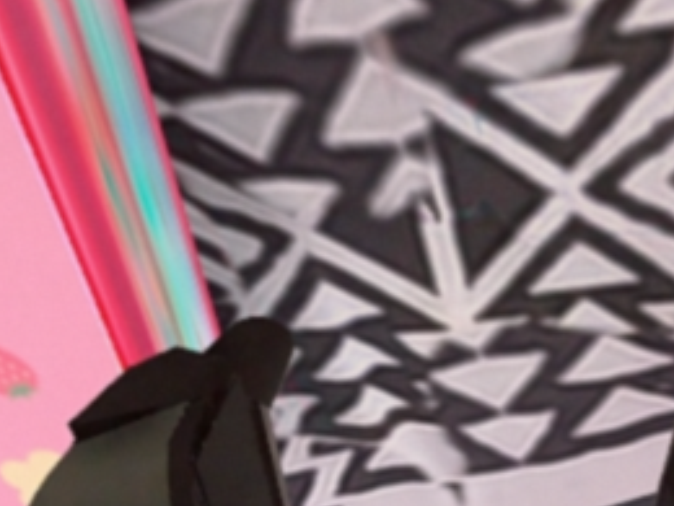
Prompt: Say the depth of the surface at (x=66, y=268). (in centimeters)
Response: about 19.3 centimeters

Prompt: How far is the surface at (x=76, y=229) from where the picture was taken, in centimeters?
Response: about 19.6 centimeters

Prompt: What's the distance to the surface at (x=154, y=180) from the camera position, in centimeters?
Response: about 23.6 centimeters

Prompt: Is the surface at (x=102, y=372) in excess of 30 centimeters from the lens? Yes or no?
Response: no

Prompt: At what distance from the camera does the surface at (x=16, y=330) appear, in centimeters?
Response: about 20.8 centimeters

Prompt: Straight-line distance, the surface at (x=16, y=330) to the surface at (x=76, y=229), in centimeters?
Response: about 3.5 centimeters

